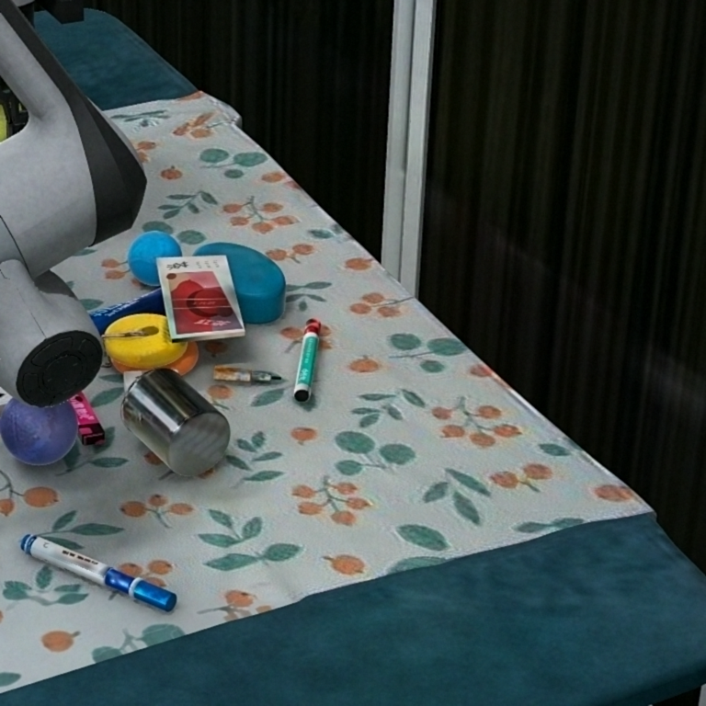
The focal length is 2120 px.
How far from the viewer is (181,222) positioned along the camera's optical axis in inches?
85.74

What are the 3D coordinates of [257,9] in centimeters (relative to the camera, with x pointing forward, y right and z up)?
(300.3, -13.5, 48.7)

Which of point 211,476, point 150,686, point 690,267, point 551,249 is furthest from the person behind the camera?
point 551,249

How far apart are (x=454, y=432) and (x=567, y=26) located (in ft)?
1.845

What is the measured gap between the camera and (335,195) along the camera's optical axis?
3088 millimetres

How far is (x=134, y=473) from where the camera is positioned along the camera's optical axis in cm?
178.5

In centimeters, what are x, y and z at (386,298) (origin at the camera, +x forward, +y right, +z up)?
(205.8, 3.3, 5.3)

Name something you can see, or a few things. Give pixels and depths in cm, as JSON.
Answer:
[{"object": "silver metal can", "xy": [152, 408], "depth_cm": 177.3}, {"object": "blue ball", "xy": [145, 267], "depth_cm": 203.3}]

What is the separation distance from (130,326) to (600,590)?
51.4 centimetres

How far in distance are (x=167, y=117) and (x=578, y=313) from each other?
513mm

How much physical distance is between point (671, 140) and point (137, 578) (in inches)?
31.64

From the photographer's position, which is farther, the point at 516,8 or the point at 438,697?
the point at 516,8

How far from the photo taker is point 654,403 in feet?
7.477

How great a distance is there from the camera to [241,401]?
1.889m

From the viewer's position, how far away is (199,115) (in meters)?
2.401

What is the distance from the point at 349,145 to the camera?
303.6cm

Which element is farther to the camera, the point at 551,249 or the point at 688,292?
the point at 551,249

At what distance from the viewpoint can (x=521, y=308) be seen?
2420 millimetres
